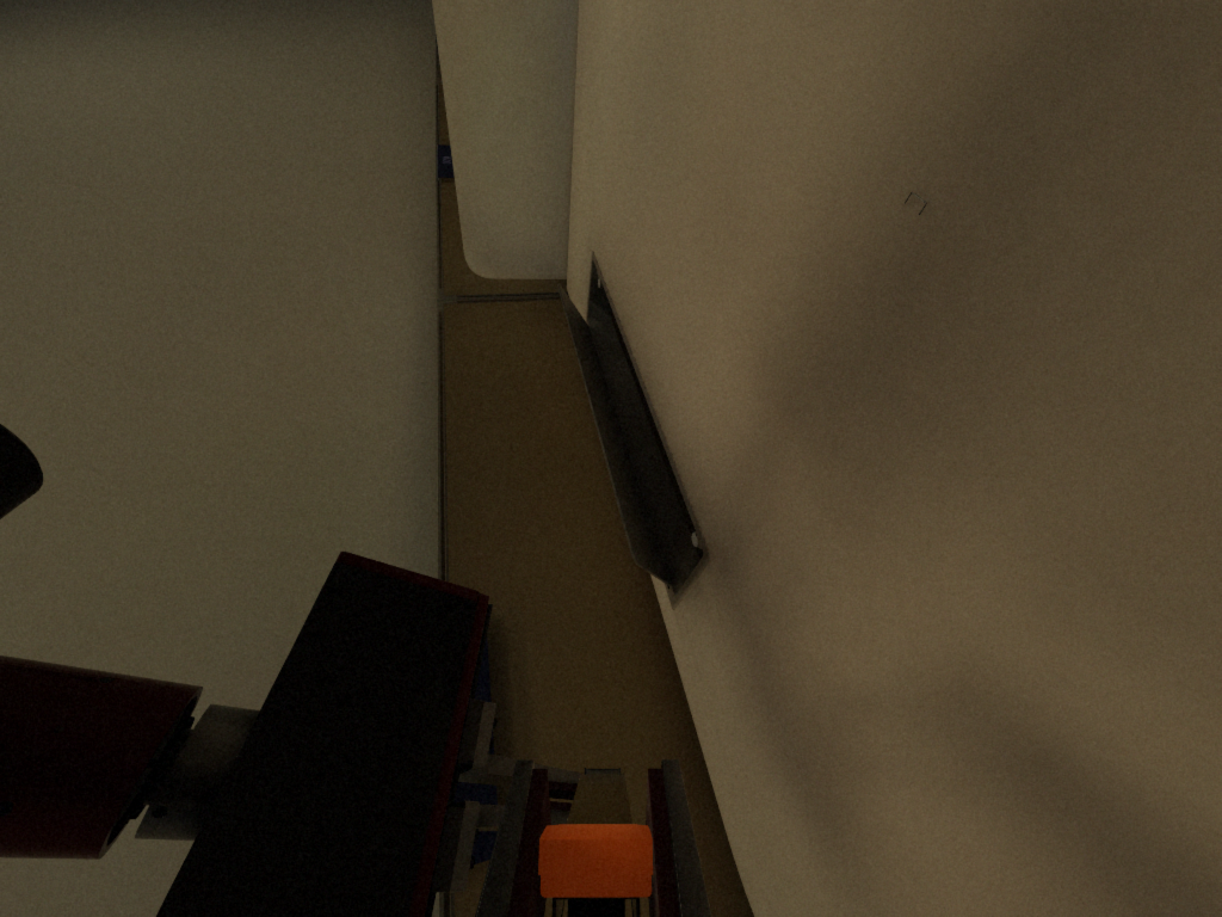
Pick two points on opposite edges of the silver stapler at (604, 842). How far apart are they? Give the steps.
Real span ~ 2.0 cm
Edge pixels: (539, 842), (652, 842)
Span in the image = 652 - 539 = 113 px
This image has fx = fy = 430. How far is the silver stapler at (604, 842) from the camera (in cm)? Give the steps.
Distance from the camera = focal length * real span / span in the image = 430 * 2.0 / 113 = 7.6 cm
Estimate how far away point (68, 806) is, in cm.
11.9
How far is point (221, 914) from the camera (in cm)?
12.2
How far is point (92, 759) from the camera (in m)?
0.124
